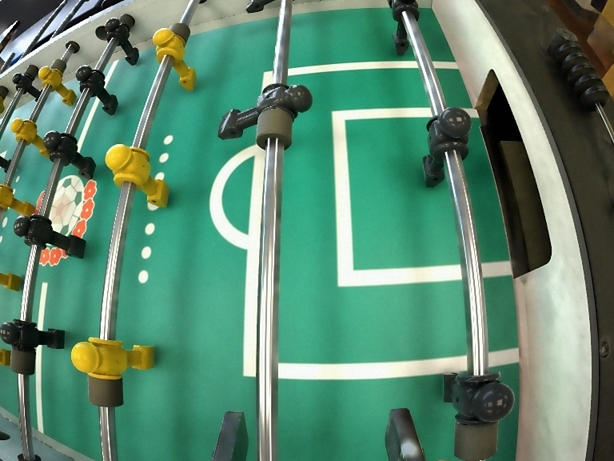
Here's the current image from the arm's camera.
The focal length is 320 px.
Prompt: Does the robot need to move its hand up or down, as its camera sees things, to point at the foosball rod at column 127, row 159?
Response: up

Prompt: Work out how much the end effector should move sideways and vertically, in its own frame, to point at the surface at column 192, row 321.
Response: left 122 mm; down 59 mm

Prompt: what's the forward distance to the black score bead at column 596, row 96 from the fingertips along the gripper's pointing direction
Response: about 94 mm

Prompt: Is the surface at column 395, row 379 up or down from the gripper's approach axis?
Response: down

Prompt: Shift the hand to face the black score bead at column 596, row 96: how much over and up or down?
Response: right 232 mm; up 170 mm

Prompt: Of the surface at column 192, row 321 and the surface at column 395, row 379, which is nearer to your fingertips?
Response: the surface at column 395, row 379

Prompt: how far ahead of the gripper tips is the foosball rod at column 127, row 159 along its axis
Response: about 174 mm

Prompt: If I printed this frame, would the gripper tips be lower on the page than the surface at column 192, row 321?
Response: yes

